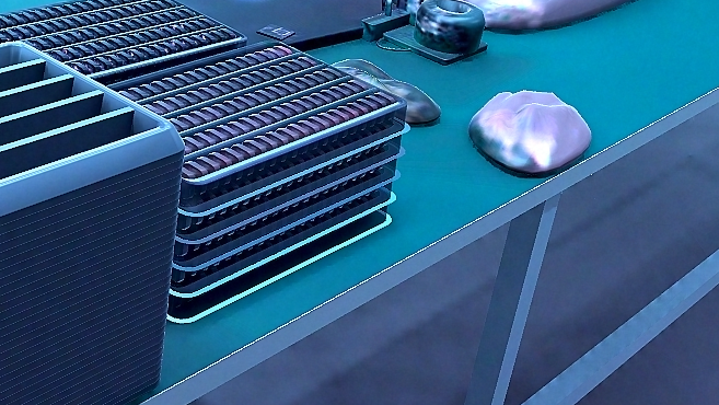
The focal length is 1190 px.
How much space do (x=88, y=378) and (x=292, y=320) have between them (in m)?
0.231

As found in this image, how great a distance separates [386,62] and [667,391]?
1.096 metres

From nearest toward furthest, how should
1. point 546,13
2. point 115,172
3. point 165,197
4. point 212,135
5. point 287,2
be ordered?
point 115,172 → point 165,197 → point 212,135 → point 287,2 → point 546,13

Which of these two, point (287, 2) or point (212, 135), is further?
point (287, 2)

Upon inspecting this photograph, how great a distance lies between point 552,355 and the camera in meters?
2.399

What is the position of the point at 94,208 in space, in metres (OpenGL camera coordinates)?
(-0.174, -0.004, -0.778)

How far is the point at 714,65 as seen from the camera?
1788 millimetres

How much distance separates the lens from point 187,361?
95.9cm

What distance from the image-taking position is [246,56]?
119.4cm

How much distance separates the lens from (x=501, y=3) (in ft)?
5.781

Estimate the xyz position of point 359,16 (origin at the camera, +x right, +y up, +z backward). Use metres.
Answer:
(0.000, 0.262, -1.678)

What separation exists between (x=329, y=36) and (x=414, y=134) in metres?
0.262

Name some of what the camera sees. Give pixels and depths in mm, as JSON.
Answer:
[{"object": "dark glossy ring", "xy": [442, 26], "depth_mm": 1613}]

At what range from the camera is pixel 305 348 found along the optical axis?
2278 mm

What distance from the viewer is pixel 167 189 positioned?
831mm

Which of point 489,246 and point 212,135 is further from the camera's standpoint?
point 489,246

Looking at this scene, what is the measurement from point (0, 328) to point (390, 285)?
1.558 feet

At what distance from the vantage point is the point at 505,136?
1380mm
